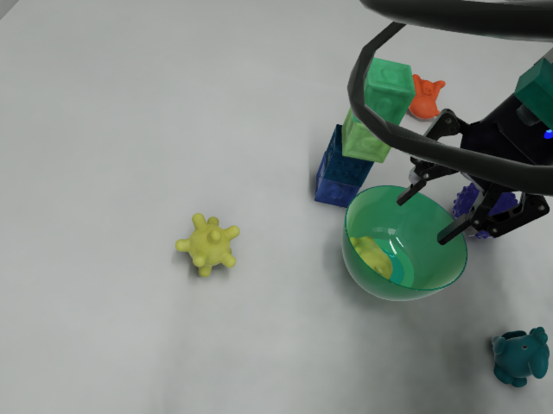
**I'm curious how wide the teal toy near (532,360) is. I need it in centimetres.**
6.3

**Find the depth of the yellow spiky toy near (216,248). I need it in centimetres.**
49.3

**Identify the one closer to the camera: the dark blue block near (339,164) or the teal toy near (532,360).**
teal toy

